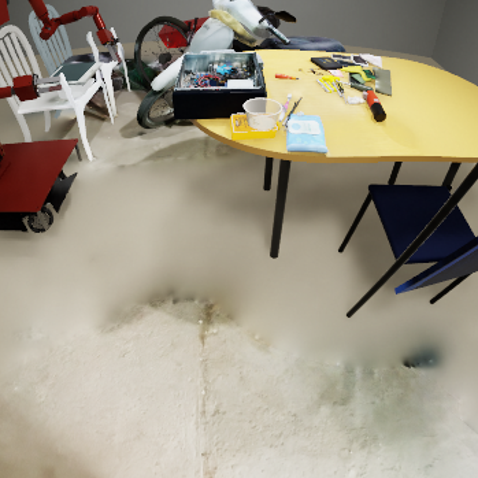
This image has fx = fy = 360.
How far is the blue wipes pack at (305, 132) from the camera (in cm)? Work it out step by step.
Real size ≈ 11.1 cm
Edge pixels: (286, 132), (324, 132)
Apparent size = 324 - 286 = 38 px
Depth = focal length × real size / apparent size = 360 × 11.1 / 38 = 105.2 cm
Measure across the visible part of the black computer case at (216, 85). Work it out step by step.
Real size ≈ 28.4 cm
Edge pixels: (173, 86), (265, 84)
Apparent size = √((265 - 173)² + (86 - 84)²) = 92 px
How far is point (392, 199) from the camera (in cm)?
125.0
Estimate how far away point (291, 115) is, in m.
1.076
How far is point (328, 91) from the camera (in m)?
1.258
